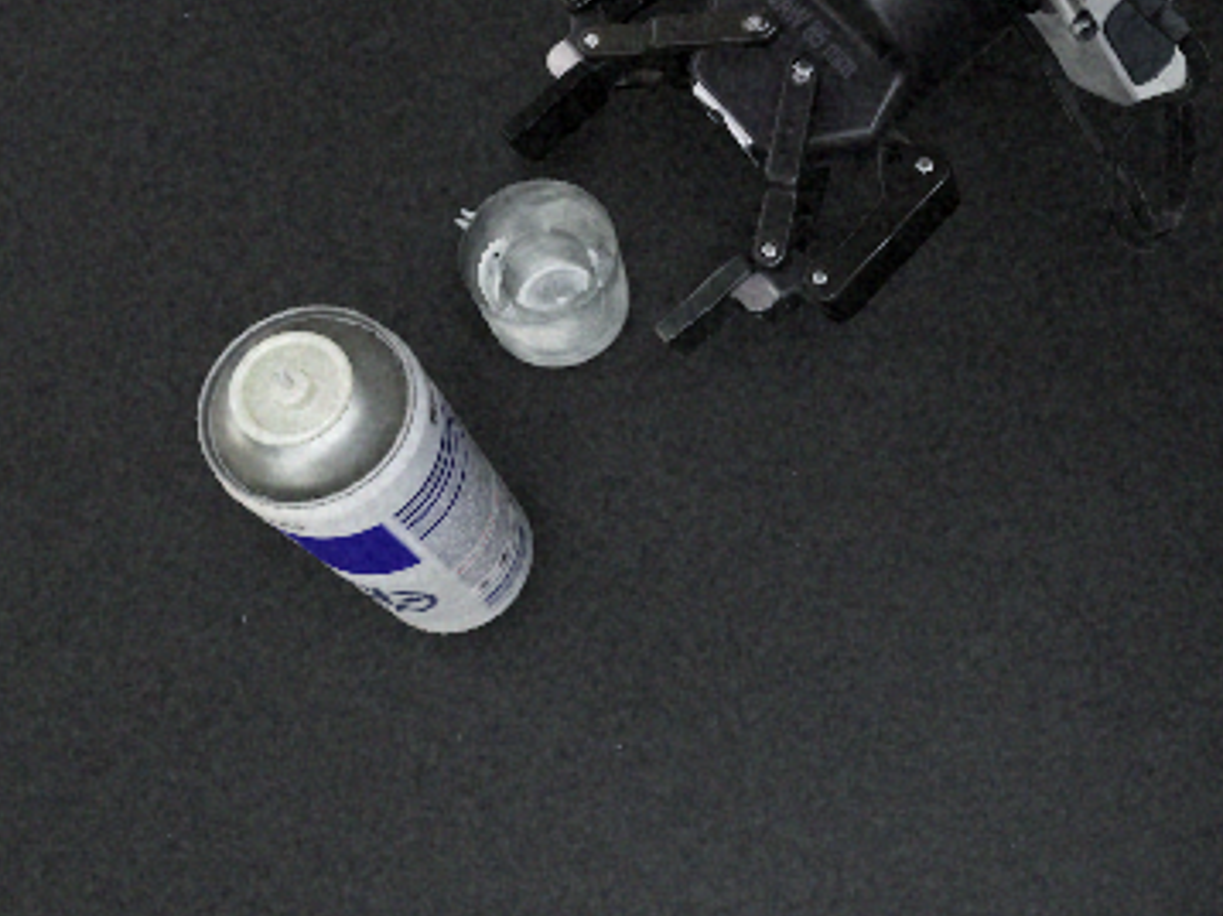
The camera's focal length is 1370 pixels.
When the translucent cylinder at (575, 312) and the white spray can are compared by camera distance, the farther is the translucent cylinder.
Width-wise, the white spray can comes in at 6 cm.
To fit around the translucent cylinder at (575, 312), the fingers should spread 6 cm.
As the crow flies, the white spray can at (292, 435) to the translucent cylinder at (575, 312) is 17 cm.
